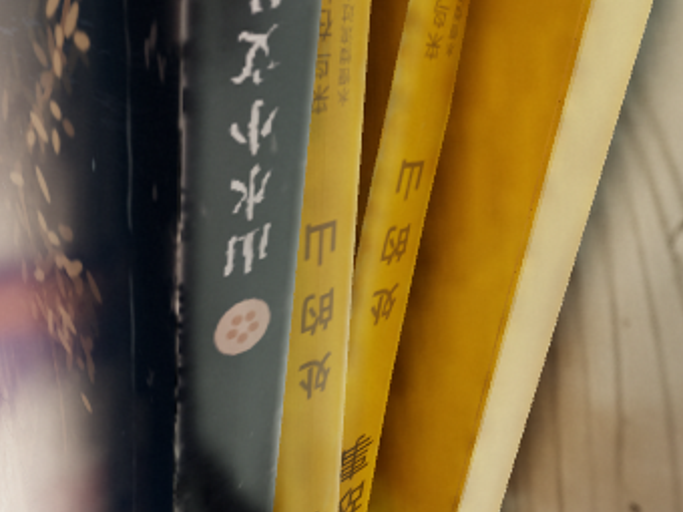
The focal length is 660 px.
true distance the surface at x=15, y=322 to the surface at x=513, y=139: 6 cm
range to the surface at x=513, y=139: 7 cm
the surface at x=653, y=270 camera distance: 8 cm
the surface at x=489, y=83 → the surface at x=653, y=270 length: 3 cm
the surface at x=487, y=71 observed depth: 7 cm
